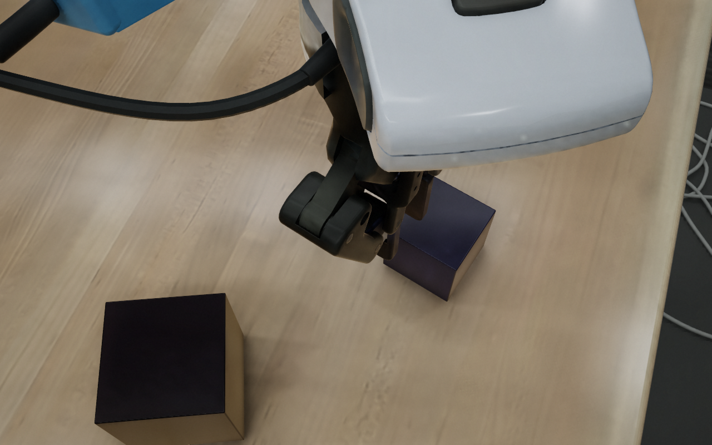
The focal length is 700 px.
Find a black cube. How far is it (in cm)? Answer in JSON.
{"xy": [198, 348], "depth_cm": 37.1}
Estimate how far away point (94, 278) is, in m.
0.465
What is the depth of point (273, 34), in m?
0.565
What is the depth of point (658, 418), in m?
1.407
